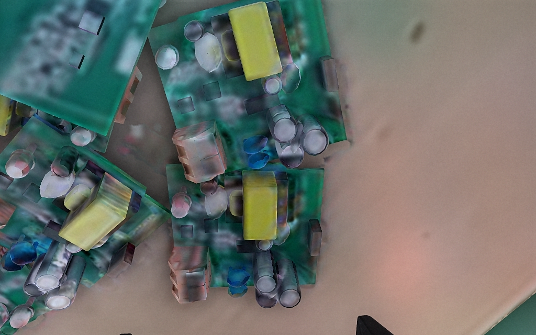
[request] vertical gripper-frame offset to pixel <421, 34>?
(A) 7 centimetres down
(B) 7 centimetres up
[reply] (B)
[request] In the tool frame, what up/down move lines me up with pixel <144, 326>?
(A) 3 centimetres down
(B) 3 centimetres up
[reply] (A)
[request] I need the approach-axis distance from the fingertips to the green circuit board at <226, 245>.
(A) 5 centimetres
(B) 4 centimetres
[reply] (B)
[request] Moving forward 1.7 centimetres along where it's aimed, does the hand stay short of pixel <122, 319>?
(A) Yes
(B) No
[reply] (A)
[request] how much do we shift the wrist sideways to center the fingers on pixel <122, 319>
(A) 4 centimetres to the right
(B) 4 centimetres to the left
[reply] (B)
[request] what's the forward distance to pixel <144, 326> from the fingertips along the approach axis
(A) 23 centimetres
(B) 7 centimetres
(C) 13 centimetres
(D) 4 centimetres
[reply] (D)
